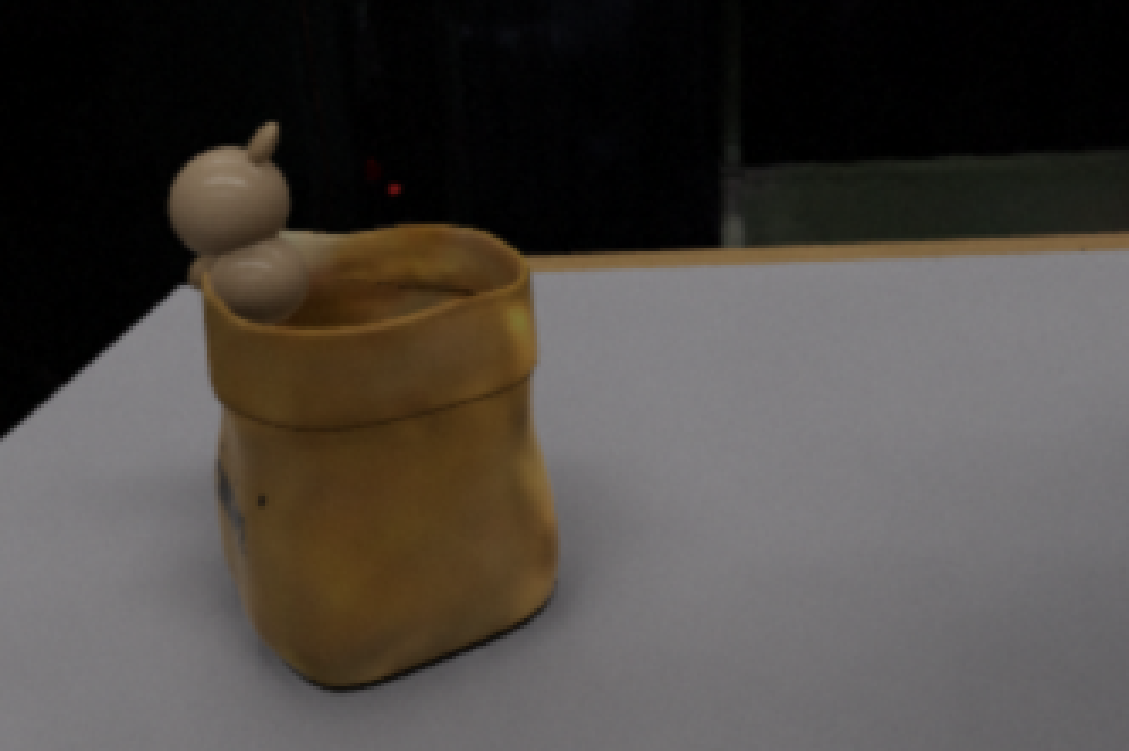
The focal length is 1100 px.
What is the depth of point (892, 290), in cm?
44.2
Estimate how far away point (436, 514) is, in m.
0.21
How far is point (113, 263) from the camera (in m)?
1.60
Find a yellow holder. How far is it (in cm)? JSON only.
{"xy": [396, 569], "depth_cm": 21.3}
